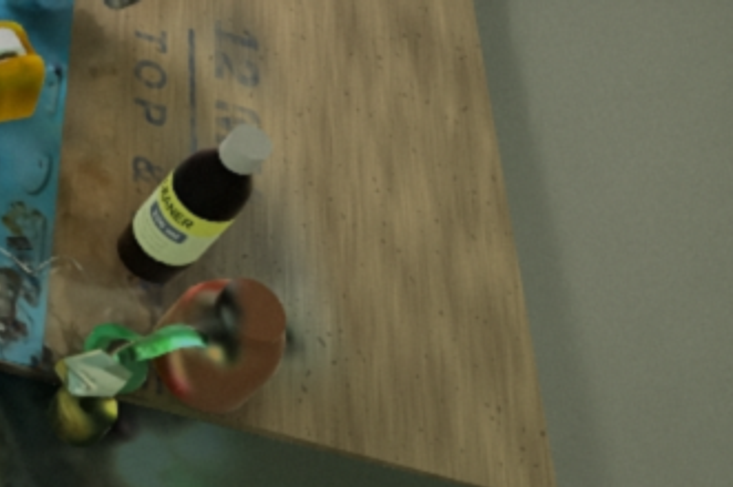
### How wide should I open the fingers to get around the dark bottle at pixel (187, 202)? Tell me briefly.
Best guess: 54mm.

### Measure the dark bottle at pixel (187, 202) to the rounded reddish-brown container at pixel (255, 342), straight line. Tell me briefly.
Roughly 106mm in a straight line.

